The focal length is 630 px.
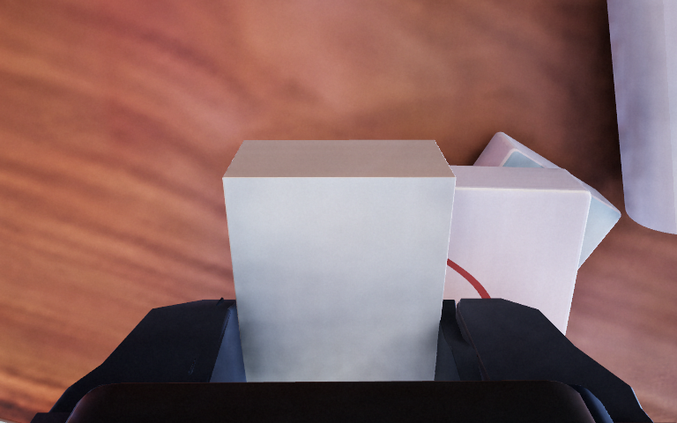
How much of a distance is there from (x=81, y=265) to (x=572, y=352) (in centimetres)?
11.9

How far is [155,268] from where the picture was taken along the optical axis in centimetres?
15.6

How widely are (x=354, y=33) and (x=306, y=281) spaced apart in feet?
0.219

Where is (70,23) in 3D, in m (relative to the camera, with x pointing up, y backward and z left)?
(0.040, -0.134, 0.057)

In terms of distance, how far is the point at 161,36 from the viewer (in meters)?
0.135

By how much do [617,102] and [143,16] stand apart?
0.327ft

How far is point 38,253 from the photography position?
0.154 metres

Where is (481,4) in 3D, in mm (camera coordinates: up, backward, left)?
(43, -133, -30)

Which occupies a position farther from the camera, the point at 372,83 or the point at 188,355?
the point at 372,83

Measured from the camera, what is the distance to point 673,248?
0.505ft

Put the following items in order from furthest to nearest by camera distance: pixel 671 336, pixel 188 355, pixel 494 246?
pixel 671 336 > pixel 494 246 > pixel 188 355

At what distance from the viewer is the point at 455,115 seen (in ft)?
0.465

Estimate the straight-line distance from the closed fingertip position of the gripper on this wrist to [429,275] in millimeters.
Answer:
21

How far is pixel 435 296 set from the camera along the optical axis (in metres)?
0.090

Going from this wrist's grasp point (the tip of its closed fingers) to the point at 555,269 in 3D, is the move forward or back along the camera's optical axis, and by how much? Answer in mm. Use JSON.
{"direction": "forward", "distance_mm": 21}

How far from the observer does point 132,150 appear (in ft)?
0.474

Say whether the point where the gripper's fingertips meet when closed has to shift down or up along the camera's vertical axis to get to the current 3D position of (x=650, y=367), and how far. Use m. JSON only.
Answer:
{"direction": "down", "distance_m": 0.022}

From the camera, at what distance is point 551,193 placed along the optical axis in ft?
0.386

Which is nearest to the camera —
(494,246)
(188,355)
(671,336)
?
(188,355)

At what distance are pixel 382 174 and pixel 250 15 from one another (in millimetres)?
68

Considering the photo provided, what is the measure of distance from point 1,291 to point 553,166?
0.136 m

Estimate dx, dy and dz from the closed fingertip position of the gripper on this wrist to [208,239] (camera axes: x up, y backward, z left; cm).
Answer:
(1.3, -5.1, 3.2)

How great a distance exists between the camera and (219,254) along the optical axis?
0.506 feet

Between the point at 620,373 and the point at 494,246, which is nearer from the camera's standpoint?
the point at 494,246

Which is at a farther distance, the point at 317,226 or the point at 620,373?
the point at 620,373

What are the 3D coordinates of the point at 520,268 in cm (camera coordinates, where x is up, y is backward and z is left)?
(-1.1, -12.3, -3.5)
